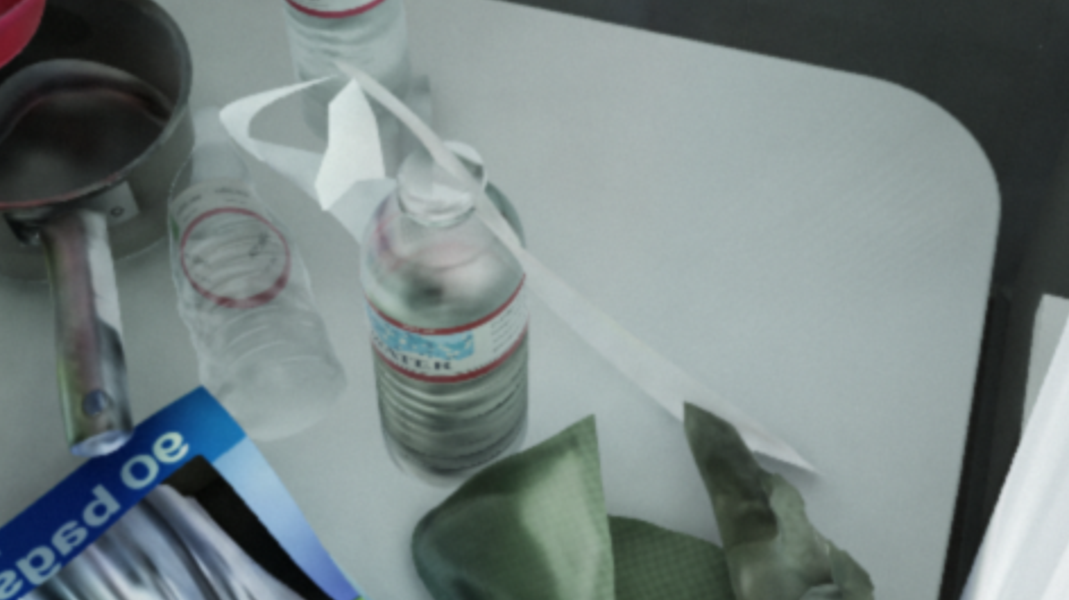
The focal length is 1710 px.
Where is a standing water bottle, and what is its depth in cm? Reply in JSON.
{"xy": [449, 379], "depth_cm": 69.0}
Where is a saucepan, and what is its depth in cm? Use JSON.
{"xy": [50, 189], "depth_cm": 89.3}
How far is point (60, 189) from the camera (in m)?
0.89
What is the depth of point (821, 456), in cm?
76.8
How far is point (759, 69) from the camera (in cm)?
92.2
